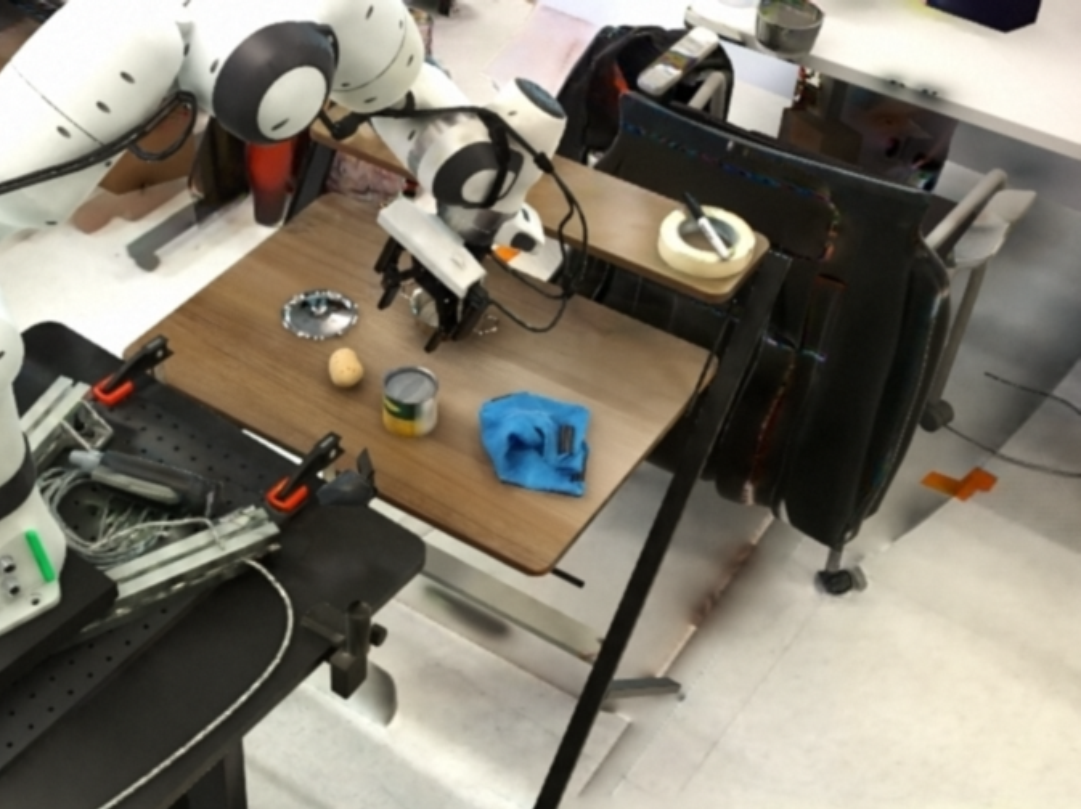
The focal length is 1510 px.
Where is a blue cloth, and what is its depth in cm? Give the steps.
Pixel: (509, 427)
Opposite edges: (481, 433), (589, 451)
Apparent size = sqrt((589 - 481)^2 + (451 - 433)^2) = 109 px
Real size: about 12.8 cm
Depth = focal length * real size / apparent size = 1510 * 12.8 / 109 = 177.3 cm
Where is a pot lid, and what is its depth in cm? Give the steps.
Pixel: (307, 312)
Opposite edges: (281, 313), (357, 313)
Apparent size = 357 - 281 = 76 px
Real size: about 9.9 cm
Depth = focal length * real size / apparent size = 1510 * 9.9 / 76 = 196.7 cm
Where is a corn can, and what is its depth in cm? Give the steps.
Pixel: (407, 421)
Opposite edges: (383, 414), (436, 414)
Apparent size = 436 - 383 = 53 px
Real size: about 6.3 cm
Depth = focal length * real size / apparent size = 1510 * 6.3 / 53 = 179.5 cm
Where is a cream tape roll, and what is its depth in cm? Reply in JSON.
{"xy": [741, 231], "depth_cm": 186.6}
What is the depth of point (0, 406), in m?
1.289
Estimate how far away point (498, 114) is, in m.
1.574
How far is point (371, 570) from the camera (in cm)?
156.9
